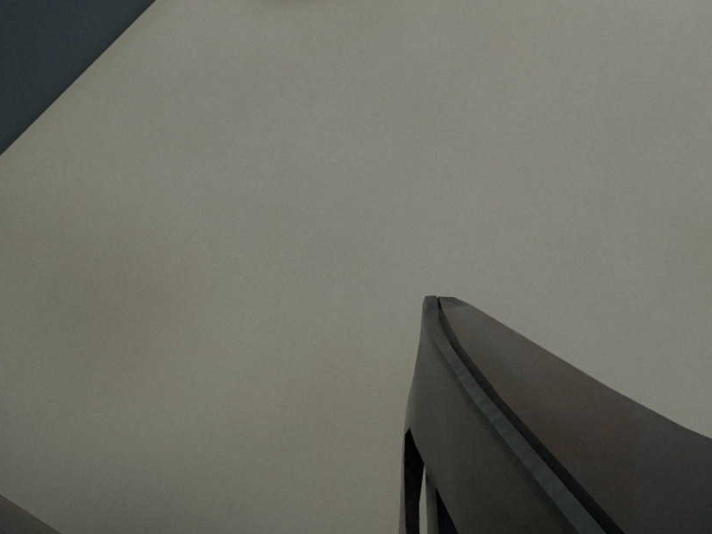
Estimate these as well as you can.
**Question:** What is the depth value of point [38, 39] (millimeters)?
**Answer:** 129 mm

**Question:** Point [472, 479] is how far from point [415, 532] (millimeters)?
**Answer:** 23 mm

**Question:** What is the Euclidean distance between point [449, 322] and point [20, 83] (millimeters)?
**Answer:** 92 mm

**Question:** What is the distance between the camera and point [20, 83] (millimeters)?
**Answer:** 130 mm

